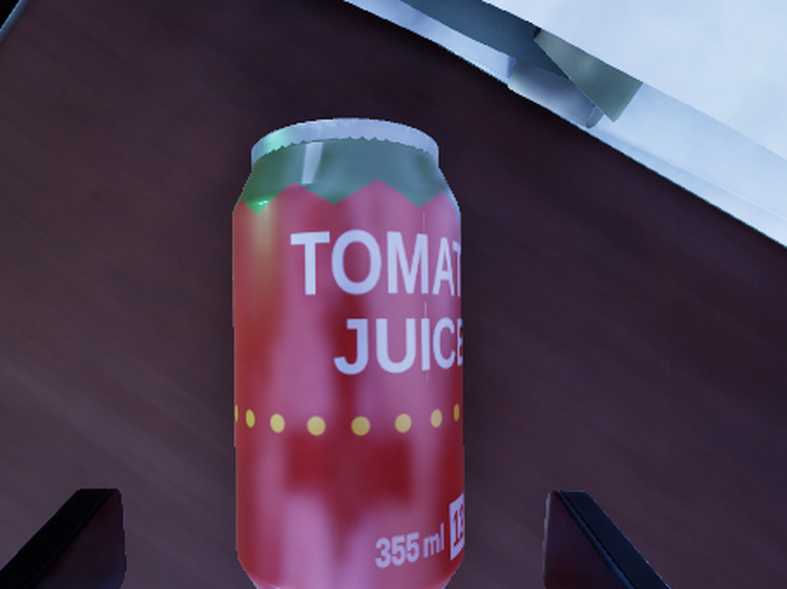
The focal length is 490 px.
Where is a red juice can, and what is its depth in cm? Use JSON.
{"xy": [340, 432], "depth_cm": 11.2}
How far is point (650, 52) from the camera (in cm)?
12.6
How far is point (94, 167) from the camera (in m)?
0.179
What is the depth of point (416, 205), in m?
0.116
